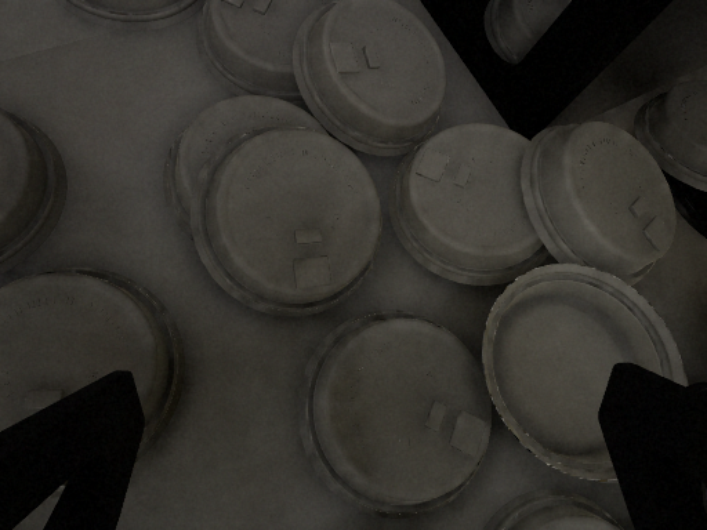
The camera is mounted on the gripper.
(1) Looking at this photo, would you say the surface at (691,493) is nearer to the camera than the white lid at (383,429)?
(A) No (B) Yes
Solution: (B) Yes
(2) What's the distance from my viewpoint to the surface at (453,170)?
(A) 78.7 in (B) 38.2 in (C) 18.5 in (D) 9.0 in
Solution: (D) 9.0 in
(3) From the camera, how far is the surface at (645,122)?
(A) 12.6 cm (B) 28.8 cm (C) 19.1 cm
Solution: (B) 28.8 cm
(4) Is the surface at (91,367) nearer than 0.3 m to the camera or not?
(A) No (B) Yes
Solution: (B) Yes
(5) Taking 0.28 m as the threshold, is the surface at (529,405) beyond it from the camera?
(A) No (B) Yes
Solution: (A) No
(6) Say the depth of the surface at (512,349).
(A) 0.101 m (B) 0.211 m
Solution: (B) 0.211 m
